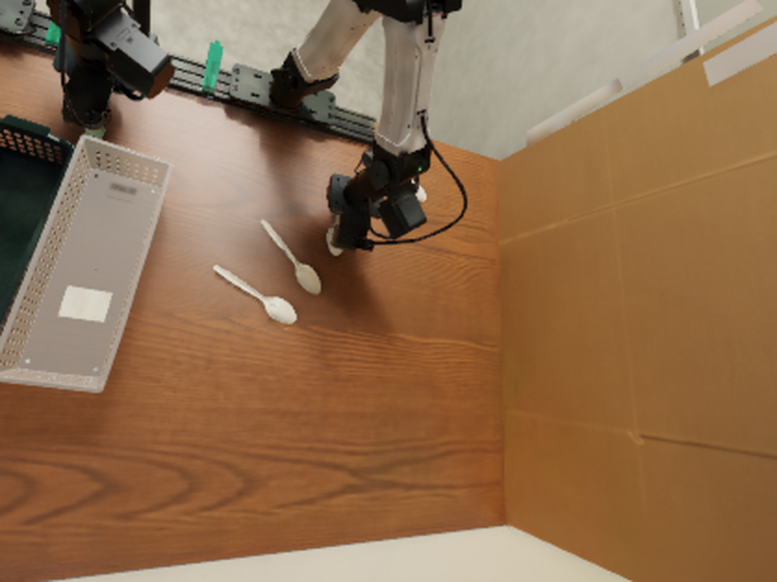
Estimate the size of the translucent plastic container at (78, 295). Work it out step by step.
True span ≈ 33.9 cm
Edges: (43, 387), (123, 146)
Span in pixels = √((123 - 43)² + (387 - 146)²) = 254 px
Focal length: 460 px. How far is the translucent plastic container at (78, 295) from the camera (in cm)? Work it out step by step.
Distance = focal length · true span / span in pixels = 460 · 33.9 / 254 = 61.4 cm
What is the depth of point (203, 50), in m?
1.643
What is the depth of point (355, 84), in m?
1.917
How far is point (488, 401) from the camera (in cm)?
96.2
